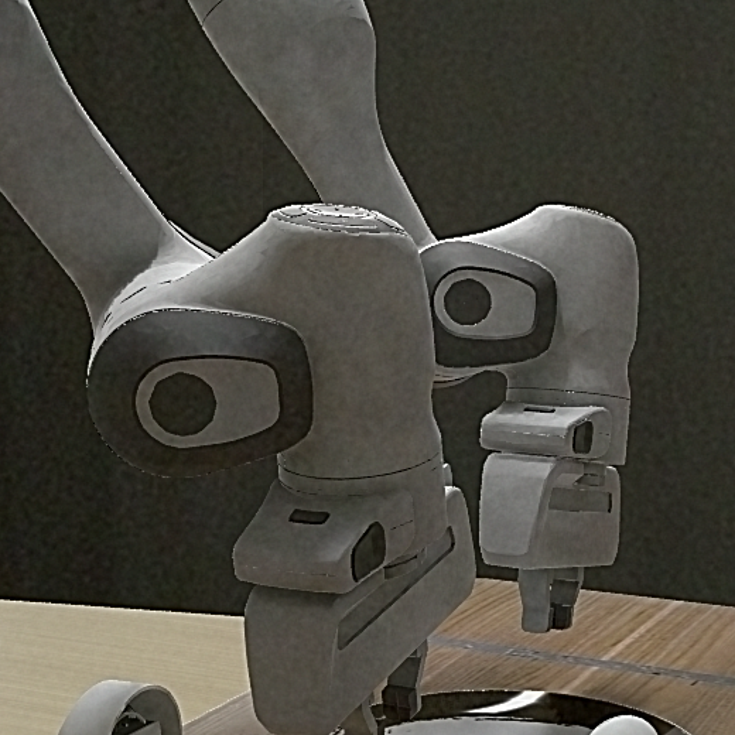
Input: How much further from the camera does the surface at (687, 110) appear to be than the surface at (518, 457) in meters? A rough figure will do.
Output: 1.5 meters
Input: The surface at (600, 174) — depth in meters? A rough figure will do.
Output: 2.6 meters
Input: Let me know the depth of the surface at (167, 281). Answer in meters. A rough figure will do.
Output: 0.8 meters
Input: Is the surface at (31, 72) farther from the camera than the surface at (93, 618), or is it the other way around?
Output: the surface at (93, 618)
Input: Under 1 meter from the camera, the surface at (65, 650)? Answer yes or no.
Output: no
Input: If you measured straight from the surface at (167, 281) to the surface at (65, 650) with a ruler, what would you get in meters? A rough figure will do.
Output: 1.5 meters
